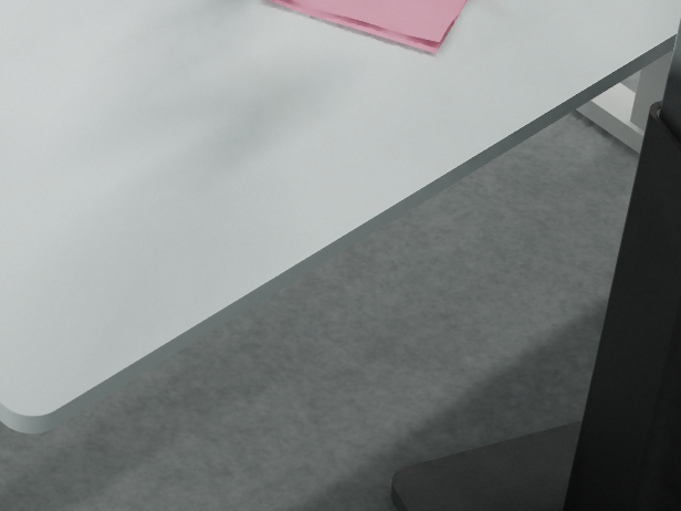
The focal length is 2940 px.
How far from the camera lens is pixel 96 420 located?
12.751ft

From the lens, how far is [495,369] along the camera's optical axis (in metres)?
4.035

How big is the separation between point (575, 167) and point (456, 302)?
36.7 cm

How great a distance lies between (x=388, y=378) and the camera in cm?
400.1

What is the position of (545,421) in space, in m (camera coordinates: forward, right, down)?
(3.970, 0.276, 0.224)

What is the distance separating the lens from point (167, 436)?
3878 mm

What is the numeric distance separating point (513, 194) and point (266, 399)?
584mm

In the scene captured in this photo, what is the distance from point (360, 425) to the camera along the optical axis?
12.893 ft

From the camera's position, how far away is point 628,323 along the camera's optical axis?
344.4 cm

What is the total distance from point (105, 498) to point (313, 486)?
272 mm

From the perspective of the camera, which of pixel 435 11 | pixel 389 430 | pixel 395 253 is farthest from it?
pixel 395 253

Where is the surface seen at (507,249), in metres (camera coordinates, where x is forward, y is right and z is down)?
(4.224, 0.240, -0.009)

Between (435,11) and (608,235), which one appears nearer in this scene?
(435,11)

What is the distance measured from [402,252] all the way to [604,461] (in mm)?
703

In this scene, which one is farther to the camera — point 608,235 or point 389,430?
point 608,235

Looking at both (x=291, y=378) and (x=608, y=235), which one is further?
(x=608, y=235)

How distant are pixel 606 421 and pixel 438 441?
0.417 metres

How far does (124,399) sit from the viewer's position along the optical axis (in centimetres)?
392.1

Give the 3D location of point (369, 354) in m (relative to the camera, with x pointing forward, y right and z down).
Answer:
(4.033, 0.040, 0.136)

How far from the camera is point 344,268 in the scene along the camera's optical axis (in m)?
4.159

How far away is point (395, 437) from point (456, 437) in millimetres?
82

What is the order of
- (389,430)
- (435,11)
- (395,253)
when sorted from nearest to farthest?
(435,11) < (389,430) < (395,253)

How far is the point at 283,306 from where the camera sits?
160.88 inches
